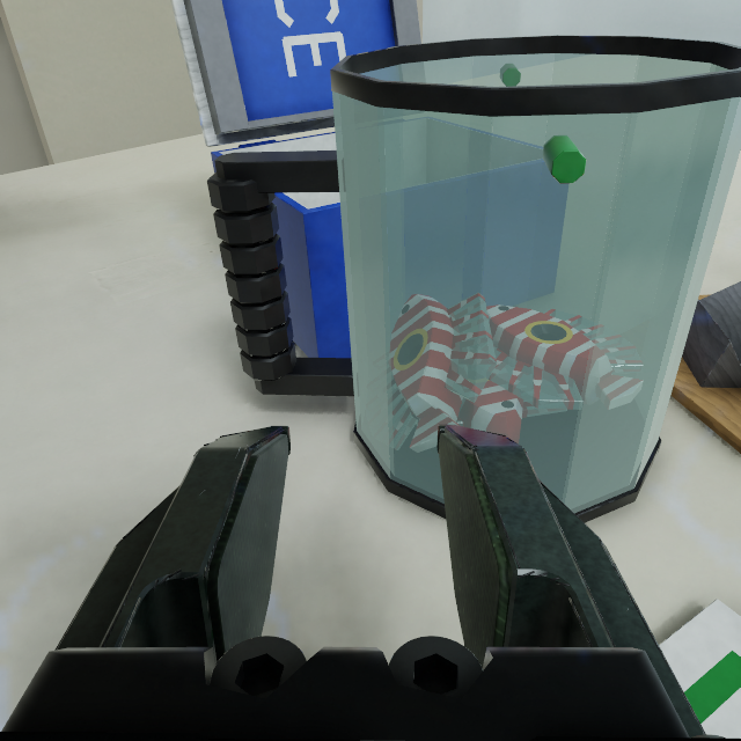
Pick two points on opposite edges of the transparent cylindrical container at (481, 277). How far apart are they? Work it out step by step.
True size ≈ 13.4 cm
Edges: (224, 274), (702, 280)
Size in the image = sqrt((702 - 224)^2 + (280 - 274)^2) = 478 px
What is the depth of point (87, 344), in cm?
28.4
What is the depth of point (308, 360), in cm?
21.9
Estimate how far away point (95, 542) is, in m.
0.182
